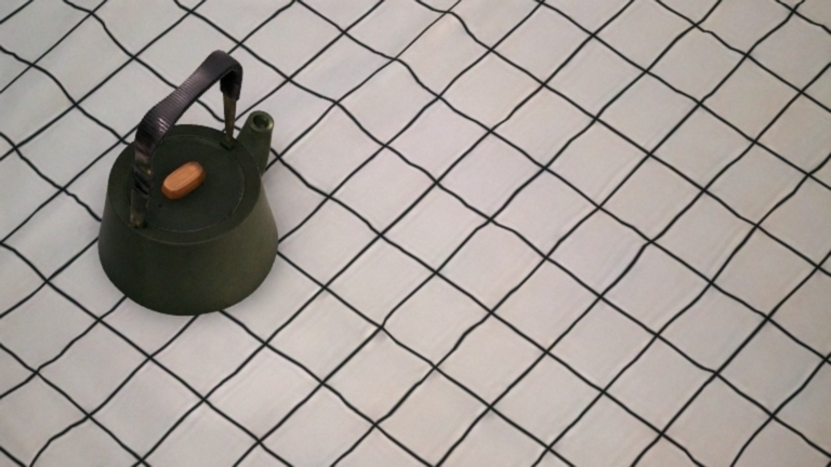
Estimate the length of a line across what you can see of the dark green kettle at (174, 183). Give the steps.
Real span ≈ 8.1 cm
Endpoints: (107, 186), (261, 180)
Apparent span = √((261 − 107)² + (186 − 180)²) = 154 px
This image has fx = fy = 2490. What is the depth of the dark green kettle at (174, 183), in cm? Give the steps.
Depth = focal length × real span / apparent span = 2490 × 8.1 / 154 = 131.0 cm
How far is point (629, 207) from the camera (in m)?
1.374
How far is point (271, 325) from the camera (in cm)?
131.9
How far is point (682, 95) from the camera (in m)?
1.422
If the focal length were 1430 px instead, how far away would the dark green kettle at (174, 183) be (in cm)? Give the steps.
Depth = focal length × real span / apparent span = 1430 × 8.1 / 154 = 75.2 cm
